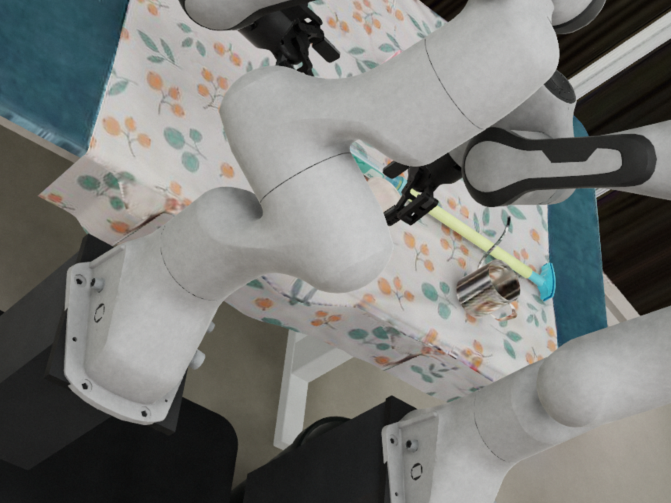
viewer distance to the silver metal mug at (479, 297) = 6.3 feet.
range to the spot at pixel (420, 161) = 4.0 feet.
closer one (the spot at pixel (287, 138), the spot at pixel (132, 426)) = The spot at pixel (287, 138).
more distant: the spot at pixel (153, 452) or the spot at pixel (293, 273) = The spot at pixel (153, 452).
